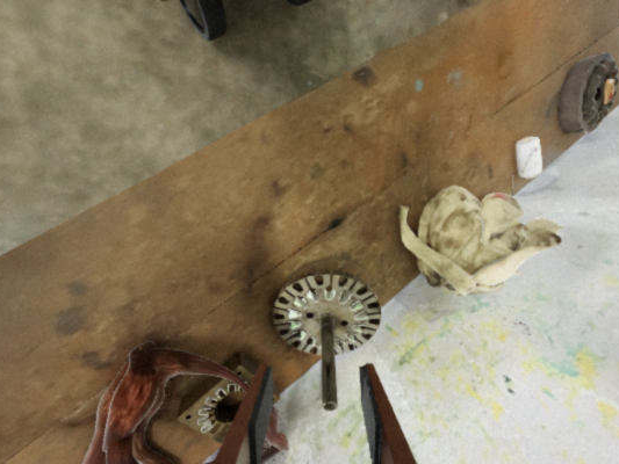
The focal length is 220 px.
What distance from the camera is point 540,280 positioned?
364mm

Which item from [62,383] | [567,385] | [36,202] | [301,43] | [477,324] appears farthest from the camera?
[301,43]

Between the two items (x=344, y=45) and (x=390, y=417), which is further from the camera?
(x=344, y=45)

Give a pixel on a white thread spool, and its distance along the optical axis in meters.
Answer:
[528,144], 0.382 meters

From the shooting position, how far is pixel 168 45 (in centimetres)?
56.3

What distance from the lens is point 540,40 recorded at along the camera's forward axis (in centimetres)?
37.0

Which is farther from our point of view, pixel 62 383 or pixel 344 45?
pixel 344 45

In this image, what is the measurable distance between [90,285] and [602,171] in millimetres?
945

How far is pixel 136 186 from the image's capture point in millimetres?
218

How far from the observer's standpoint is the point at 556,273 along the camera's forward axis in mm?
361

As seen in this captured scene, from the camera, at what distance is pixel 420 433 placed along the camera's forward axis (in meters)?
0.286

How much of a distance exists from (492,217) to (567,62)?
40.3 cm

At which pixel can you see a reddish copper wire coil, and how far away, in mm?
(117,414), 223 mm

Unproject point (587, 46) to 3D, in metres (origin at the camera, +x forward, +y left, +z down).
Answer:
(0.423, -0.557, -0.371)

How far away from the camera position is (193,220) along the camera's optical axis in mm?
242

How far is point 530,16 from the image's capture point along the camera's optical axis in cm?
34.9

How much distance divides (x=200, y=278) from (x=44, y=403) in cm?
18.0

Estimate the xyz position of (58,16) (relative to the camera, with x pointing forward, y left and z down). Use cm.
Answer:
(49.3, 51.8, -44.7)

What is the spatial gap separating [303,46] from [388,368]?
846 mm

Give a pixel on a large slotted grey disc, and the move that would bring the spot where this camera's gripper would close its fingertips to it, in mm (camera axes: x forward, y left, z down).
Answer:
[329,319], offset (142, -21, 17)
